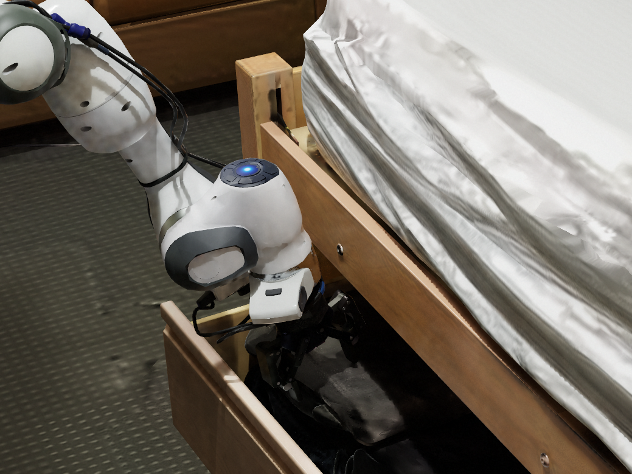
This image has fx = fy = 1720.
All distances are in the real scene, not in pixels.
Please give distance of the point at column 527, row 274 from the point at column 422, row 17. 0.42 m
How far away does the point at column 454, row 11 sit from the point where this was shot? 2.09 m
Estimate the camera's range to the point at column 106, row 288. 3.87 m
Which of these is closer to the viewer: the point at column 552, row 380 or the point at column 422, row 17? The point at column 552, row 380
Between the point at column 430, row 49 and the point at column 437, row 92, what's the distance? 0.08 m
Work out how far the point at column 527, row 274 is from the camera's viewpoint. 1.74 m
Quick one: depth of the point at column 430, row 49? 1.96 m
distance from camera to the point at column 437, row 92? 1.90 m
